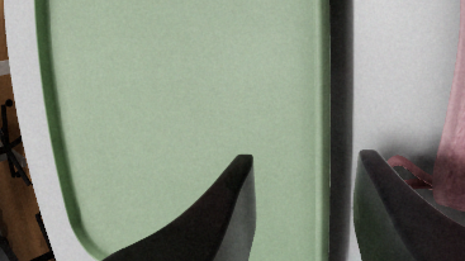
How much further along its pointing direction must the tool tip go to reach the level of the spot at (82,259)?
a. 6 in
b. 3 in
a
Before approaching the spot at (82,259), how far must I move horizontally and vertically to be lined up?
a. left by 9 in, down by 9 in
b. left by 9 in, up by 9 in
c. right by 9 in, down by 9 in
d. right by 9 in, up by 9 in
a
